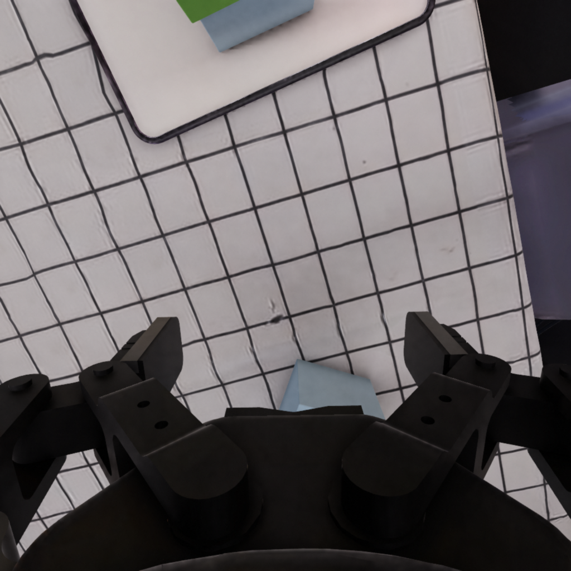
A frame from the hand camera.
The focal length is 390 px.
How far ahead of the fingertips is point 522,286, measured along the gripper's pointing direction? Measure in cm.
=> It's 17.0 cm.
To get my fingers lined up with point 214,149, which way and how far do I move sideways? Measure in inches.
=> 2.2 in to the left, more or less.
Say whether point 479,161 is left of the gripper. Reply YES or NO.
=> NO.
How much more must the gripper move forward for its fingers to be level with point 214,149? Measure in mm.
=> 167 mm or so.
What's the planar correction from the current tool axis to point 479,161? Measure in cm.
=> Shift 14.3 cm to the right and 6.4 cm up.
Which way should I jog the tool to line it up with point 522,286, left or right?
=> Right.
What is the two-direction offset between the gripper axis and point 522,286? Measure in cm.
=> To center point 522,286 on the tool axis, the gripper moves 19.3 cm to the right and 3.5 cm down.
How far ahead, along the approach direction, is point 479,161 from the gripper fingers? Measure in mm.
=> Around 170 mm forward.
